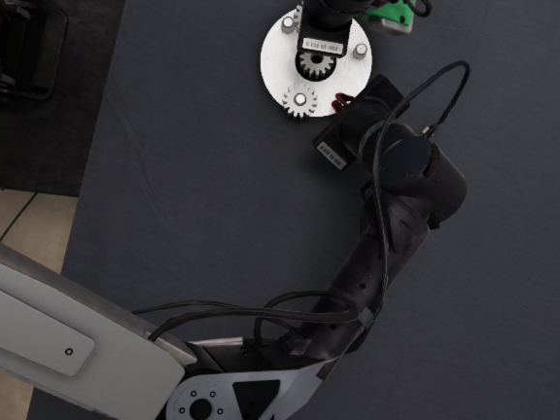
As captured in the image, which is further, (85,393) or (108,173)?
(108,173)

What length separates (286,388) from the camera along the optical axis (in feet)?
1.802

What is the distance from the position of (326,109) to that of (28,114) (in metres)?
0.848

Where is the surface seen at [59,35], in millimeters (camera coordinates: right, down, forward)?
(-471, -373, 1425)

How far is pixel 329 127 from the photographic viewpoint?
74.6cm

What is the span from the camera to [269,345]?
0.603 meters

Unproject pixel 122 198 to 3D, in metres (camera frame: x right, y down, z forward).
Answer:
(-0.201, -0.014, 0.850)

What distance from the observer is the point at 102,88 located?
1428 mm

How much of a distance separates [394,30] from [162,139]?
1.050 ft

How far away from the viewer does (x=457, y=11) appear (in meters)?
0.837

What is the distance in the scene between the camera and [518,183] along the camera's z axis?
0.840 m

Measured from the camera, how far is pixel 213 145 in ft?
2.777

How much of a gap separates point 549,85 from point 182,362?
577 millimetres

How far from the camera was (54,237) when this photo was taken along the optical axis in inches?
69.17

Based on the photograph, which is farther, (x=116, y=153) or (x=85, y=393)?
(x=116, y=153)

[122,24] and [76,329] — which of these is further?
[122,24]

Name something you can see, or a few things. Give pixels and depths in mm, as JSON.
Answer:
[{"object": "planetary gear", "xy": [324, 64], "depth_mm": 816}, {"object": "silver gear", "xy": [308, 103], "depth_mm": 810}]

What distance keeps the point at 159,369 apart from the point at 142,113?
426 mm
